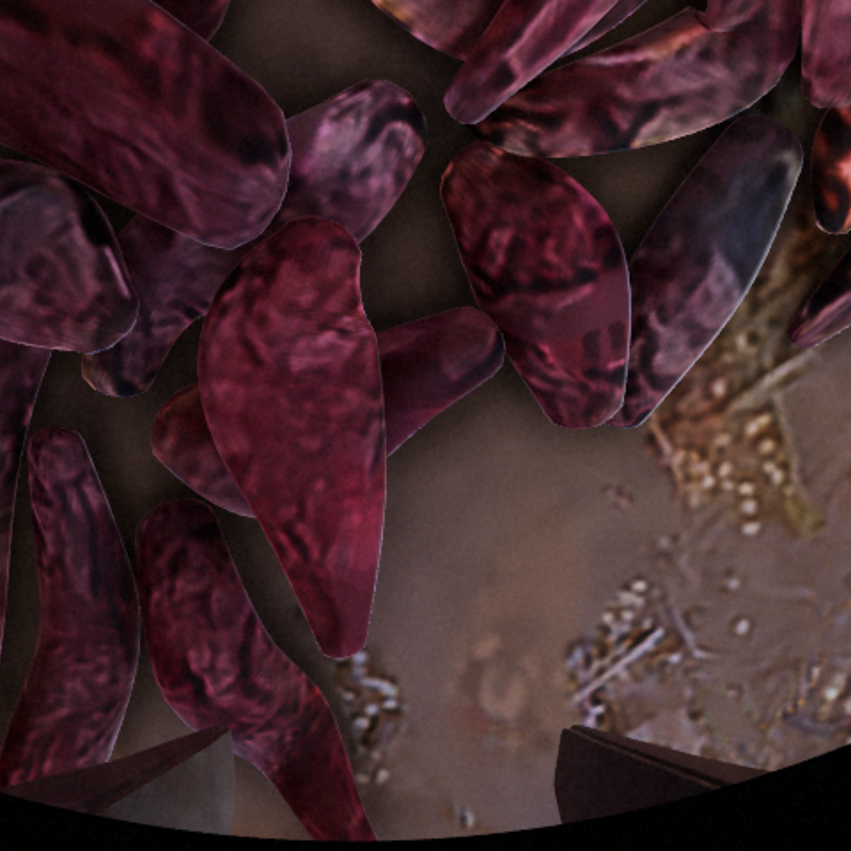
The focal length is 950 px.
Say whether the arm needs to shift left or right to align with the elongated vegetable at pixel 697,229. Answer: For the elongated vegetable at pixel 697,229, it's right.
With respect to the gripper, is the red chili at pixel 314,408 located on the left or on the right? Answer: Left, as far as I can tell.
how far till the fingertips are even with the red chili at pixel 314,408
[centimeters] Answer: Close to 6.9 centimeters.
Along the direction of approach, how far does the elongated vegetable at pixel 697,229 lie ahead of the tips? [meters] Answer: The elongated vegetable at pixel 697,229: 0.092 meters.
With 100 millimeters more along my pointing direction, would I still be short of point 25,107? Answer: no
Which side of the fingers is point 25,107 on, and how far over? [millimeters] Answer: About 65 millimeters left.
